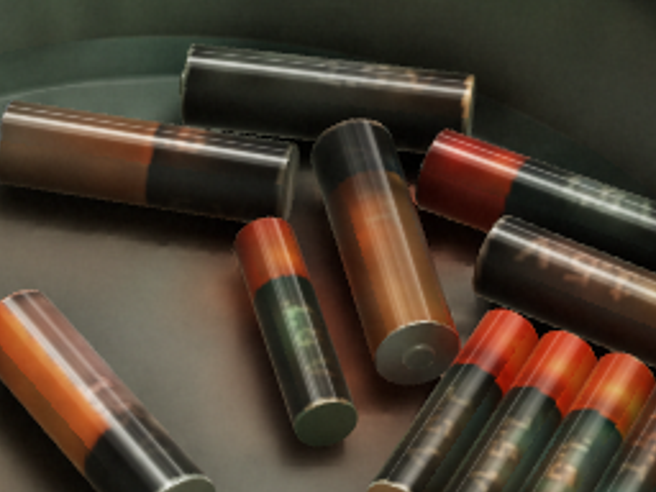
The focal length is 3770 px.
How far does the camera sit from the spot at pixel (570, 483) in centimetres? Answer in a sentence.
In camera coordinates, the spot at pixel (570, 483) has a depth of 58.7 cm.

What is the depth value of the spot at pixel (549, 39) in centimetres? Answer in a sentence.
The camera sees the spot at pixel (549, 39) at a depth of 64.8 cm.

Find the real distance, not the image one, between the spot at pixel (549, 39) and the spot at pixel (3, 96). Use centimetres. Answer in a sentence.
Measured point to point, the spot at pixel (549, 39) and the spot at pixel (3, 96) are 9.6 cm apart.

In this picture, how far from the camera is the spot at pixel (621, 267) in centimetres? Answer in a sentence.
The depth of the spot at pixel (621, 267) is 61.4 cm.

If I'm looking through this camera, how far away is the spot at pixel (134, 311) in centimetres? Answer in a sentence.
The camera's distance to the spot at pixel (134, 311) comes out to 62.5 cm.

